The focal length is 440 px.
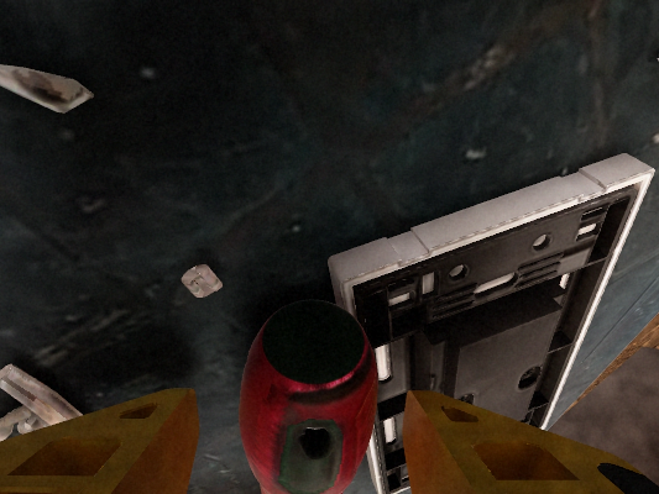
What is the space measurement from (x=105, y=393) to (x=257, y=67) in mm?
74

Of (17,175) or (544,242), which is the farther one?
(544,242)

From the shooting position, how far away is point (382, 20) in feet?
0.212

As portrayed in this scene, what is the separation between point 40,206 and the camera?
65 mm

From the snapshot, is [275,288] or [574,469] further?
[275,288]

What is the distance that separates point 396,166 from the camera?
0.082 m

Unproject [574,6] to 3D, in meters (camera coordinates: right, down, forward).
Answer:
(0.040, -0.040, 0.074)

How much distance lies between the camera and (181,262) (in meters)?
0.079

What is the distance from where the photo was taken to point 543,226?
0.094 m

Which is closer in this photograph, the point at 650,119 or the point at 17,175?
the point at 17,175

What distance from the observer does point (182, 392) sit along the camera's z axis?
0.282ft

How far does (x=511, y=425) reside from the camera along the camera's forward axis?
0.248ft

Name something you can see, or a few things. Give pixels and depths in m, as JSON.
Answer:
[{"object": "pale pointed scrap", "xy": [68, 89], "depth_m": 0.053}, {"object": "small white plastic scrap", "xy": [29, 385], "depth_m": 0.080}]

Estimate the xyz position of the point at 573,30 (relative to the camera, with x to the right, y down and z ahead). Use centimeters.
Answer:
(4.2, -3.7, 7.6)

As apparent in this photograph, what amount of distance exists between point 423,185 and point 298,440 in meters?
0.052

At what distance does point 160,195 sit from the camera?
70mm

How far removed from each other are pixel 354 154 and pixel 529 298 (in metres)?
0.060

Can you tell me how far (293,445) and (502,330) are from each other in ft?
0.175
